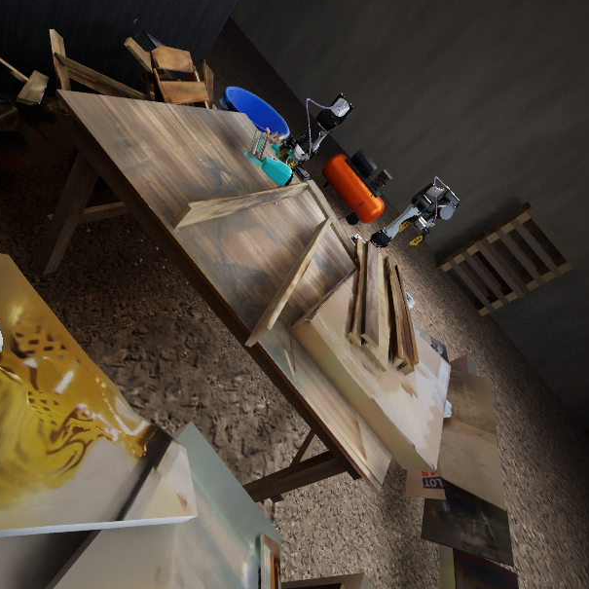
Question: For this image, determine the depth of the spot at (181, 539).
Answer: 88 centimetres

Question: For this image, determine the depth of the long wood strip located at (312, 247).
Answer: 141 centimetres

Question: For this image, determine the depth of the wooden strip located at (407, 370).
Answer: 132 centimetres

Question: For this image, determine the depth of the long narrow wooden plank located at (207, 210).
Answer: 117 centimetres

Question: For this image, determine the depth of the cardboard box located at (415, 432).
Answer: 119 centimetres

Question: For this image, determine the depth of the teal nail gun located at (281, 178).
Answer: 152 centimetres

Question: How far off is the spot at (220, 543) from whoever took this picture?
Answer: 93 centimetres

